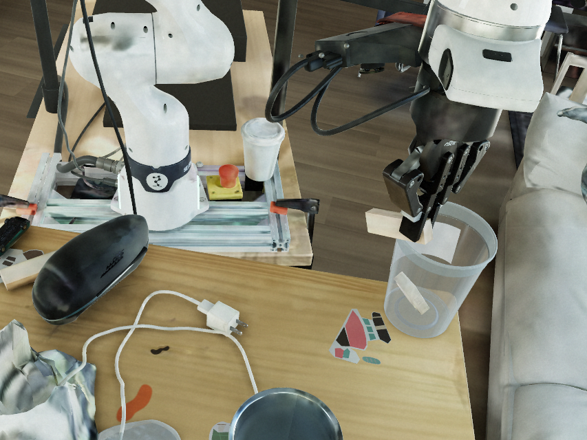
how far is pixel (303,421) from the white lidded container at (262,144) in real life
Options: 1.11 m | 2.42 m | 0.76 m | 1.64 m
0.76 m
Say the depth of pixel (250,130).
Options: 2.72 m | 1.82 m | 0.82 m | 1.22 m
1.22 m
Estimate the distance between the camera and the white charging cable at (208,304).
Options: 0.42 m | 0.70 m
0.70 m
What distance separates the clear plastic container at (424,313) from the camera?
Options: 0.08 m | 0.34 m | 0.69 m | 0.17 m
0.69 m
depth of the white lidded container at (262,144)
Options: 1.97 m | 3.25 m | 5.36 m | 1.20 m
1.20 m
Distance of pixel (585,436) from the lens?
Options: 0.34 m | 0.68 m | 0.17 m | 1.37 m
1.37 m
